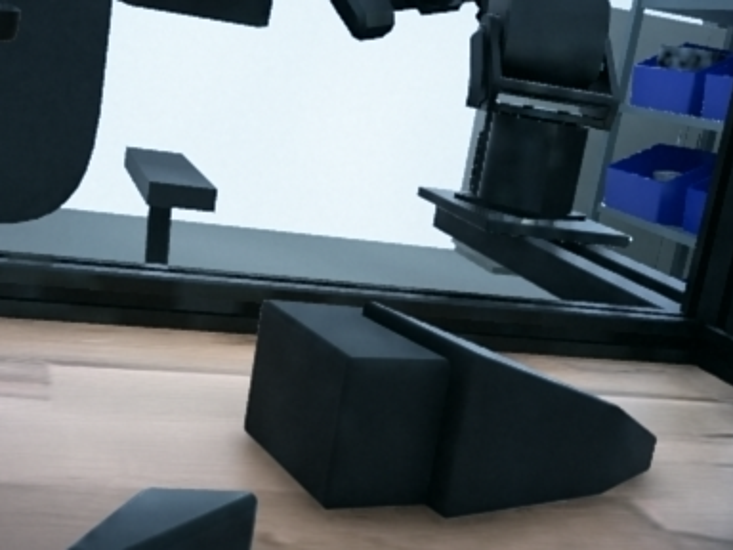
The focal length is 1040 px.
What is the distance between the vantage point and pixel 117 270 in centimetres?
37.3

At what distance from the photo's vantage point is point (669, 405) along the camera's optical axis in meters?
0.395

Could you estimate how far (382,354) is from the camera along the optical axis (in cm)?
25.3

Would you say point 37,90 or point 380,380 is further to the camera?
point 37,90

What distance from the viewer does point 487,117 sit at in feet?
2.253

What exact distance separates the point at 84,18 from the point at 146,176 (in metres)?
0.372

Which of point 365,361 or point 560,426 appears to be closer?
point 365,361

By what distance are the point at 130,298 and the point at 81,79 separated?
3.370 ft

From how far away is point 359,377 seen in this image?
0.808 feet

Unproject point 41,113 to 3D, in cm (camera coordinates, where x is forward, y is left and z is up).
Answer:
(131.8, 41.6, 20.6)

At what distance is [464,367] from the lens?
253mm

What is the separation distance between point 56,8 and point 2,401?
1129 mm

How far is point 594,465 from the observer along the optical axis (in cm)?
28.6

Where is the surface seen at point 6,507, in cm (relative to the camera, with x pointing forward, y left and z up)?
(23.0, 8.0, -5.2)

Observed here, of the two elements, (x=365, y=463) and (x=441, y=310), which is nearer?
(x=365, y=463)

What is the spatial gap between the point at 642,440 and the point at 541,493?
4.6 centimetres

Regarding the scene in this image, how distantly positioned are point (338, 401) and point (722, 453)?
165 mm

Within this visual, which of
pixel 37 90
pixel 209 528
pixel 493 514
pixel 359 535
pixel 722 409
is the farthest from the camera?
pixel 37 90

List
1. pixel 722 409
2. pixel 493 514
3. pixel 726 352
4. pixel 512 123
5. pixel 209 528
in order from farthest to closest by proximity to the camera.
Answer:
pixel 512 123
pixel 726 352
pixel 722 409
pixel 493 514
pixel 209 528

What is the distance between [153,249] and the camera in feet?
3.914

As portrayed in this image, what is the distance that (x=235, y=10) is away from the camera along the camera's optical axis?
183 millimetres

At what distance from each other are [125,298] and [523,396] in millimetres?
173

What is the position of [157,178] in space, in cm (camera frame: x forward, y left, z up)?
(106.0, 21.4, 9.9)
